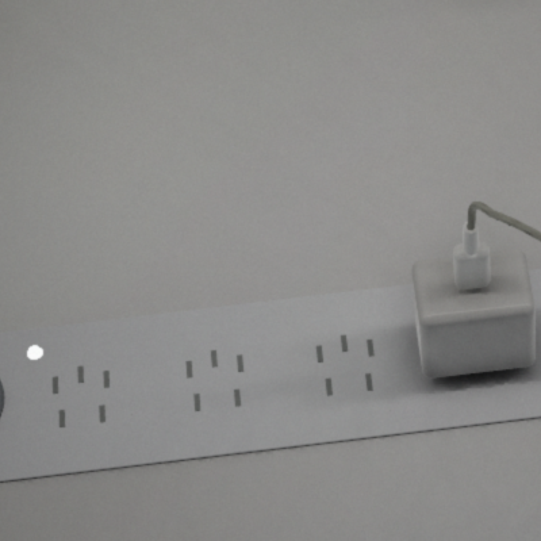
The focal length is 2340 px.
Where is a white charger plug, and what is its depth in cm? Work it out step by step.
Pixel: (486, 325)
Opposite edges: (413, 304), (531, 290)
Apparent size = sqrt((531 - 413)**2 + (304 - 290)**2) = 119 px
Real size ~ 3.6 cm
Depth = focal length * real size / apparent size = 2340 * 3.6 / 119 = 70.8 cm
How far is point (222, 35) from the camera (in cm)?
83.4
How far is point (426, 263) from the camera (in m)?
0.727
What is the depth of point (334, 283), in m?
0.767
